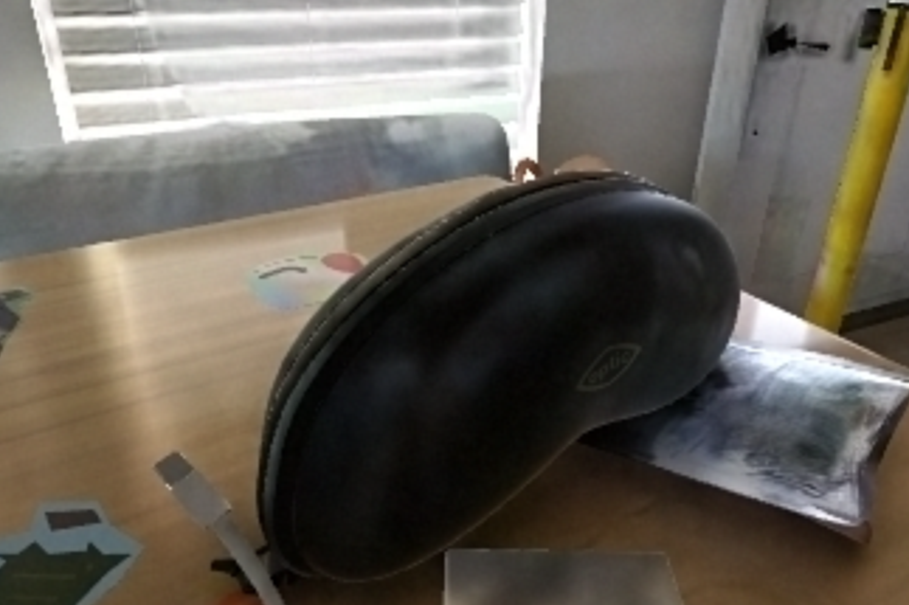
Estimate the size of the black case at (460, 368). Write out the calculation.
True size ≈ 13.6 cm
Edge pixels: (256, 500), (703, 213)
Size in pixels = √((703 − 256)² + (500 − 213)²) = 531 px
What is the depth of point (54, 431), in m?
0.235
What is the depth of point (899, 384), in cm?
22.3
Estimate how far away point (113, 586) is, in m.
0.181
